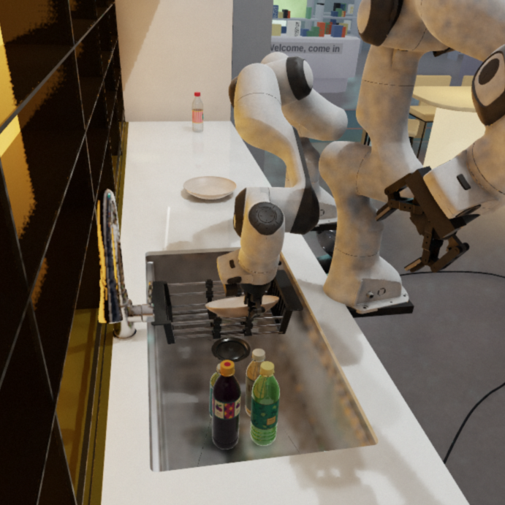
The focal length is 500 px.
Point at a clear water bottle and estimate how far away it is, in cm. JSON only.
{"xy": [196, 101], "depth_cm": 251.9}
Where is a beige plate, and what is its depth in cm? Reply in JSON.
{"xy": [220, 191], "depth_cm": 188.4}
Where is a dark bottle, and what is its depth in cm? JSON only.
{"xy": [229, 416], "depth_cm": 108.8}
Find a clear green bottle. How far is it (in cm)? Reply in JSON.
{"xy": [267, 414], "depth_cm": 110.7}
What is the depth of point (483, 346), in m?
2.504
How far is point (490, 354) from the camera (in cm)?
244.6
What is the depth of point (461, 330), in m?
2.609
